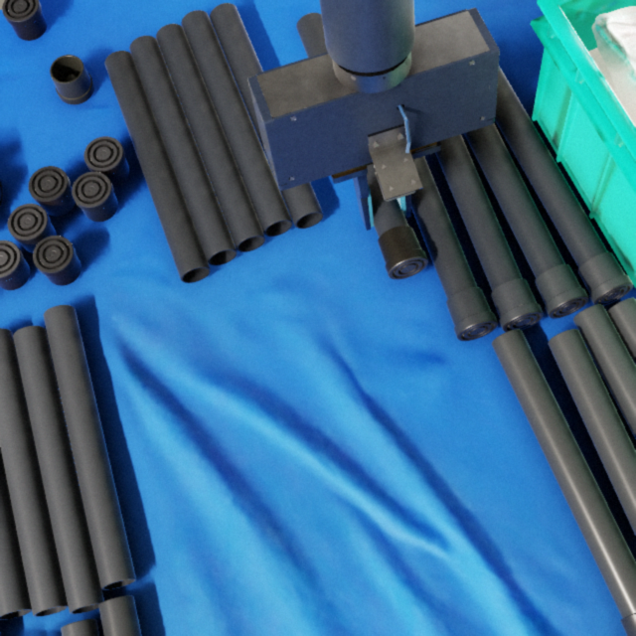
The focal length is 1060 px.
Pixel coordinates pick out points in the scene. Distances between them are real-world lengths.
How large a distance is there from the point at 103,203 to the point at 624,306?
1.356 ft

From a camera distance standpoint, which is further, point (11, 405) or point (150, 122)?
point (150, 122)

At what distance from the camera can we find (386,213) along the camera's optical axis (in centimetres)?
81.5

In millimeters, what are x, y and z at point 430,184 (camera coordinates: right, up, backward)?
(90, 106, -839)

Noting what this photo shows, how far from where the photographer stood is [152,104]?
887 millimetres

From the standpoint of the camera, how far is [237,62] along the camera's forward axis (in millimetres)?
894

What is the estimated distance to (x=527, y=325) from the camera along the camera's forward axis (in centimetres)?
81.0

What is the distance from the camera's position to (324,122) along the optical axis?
2.264ft

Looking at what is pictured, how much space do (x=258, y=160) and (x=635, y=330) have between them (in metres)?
0.324

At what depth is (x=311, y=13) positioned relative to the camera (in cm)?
89.2

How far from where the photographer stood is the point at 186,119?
0.884 meters

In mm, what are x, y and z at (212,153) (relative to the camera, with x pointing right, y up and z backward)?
(-86, 134, -861)

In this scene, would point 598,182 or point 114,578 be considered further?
point 598,182

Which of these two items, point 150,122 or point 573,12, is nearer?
point 573,12

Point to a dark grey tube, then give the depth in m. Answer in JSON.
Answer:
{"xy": [27, 350], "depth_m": 0.807}

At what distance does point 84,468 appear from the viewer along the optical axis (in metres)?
0.771

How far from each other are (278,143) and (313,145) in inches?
1.02

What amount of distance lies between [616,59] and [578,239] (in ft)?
0.450
